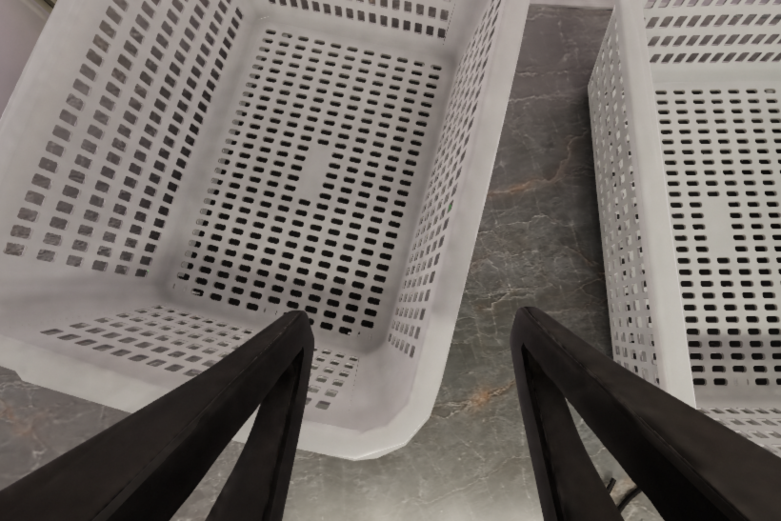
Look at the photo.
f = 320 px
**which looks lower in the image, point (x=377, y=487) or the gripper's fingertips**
In the image, point (x=377, y=487) appears lower than the gripper's fingertips.

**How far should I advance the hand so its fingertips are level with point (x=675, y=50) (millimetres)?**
Still 254 mm.

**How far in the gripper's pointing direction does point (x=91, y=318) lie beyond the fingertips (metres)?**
About 0.079 m along the axis.

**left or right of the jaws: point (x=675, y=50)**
Right for point (x=675, y=50).

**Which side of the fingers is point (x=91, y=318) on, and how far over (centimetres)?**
Roughly 19.9 cm left.

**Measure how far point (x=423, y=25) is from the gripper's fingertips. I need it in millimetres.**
About 292 mm.

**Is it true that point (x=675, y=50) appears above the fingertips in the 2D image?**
Yes.

